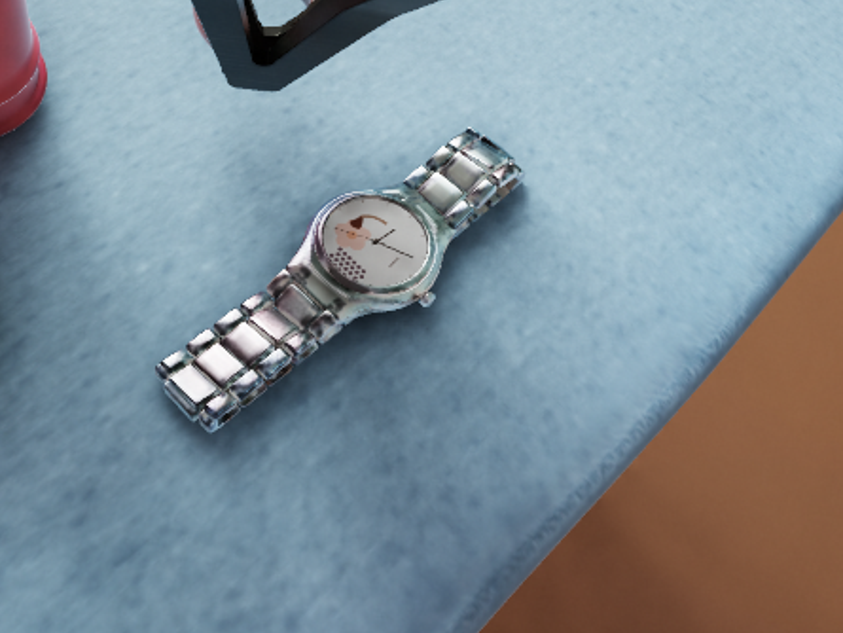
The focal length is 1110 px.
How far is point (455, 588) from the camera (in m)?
0.212
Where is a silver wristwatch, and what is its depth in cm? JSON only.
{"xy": [393, 251], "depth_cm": 24.0}
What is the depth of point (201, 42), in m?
0.269
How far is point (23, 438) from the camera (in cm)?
21.3
